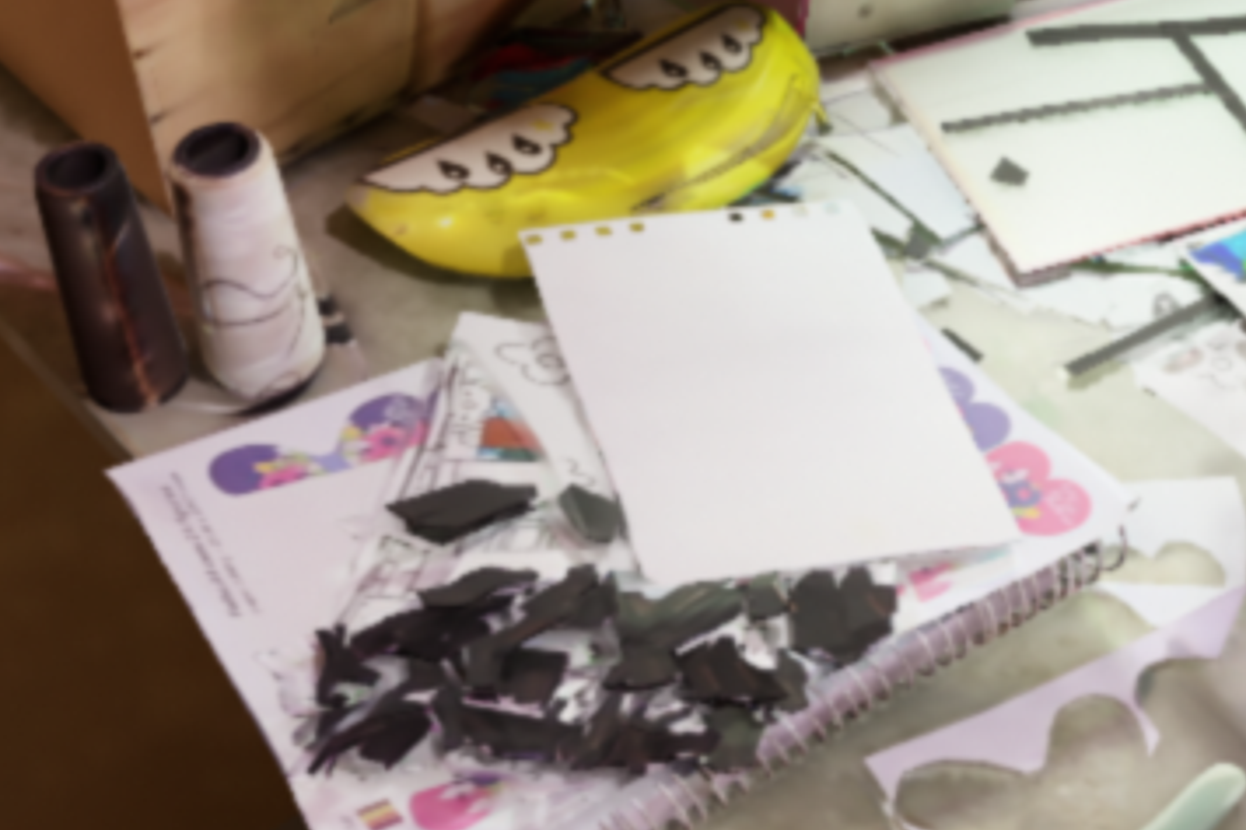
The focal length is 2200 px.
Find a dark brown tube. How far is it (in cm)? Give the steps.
Pixel: (85, 180)
Opposite edges: (59, 290), (157, 264)
Span in the image = sqrt((157 - 59)^2 + (290 - 264)^2) = 101 px
Real span: about 3.9 cm
Distance from the camera = focal length * real span / span in the image = 2200 * 3.9 / 101 = 85.0 cm
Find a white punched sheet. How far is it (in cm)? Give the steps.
Pixel: (789, 386)
Opposite edges: (599, 449), (920, 331)
Span in the image = sqrt((920 - 599)^2 + (449 - 331)^2) = 342 px
Real span: about 13.7 cm
Distance from the camera = focal length * real span / span in the image = 2200 * 13.7 / 342 = 88.1 cm
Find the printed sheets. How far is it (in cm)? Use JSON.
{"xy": [253, 558], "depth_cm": 80.1}
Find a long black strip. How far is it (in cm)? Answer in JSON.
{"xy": [1209, 68], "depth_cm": 97.0}
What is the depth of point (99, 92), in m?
0.984
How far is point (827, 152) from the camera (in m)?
0.973
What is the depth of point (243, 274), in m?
0.856
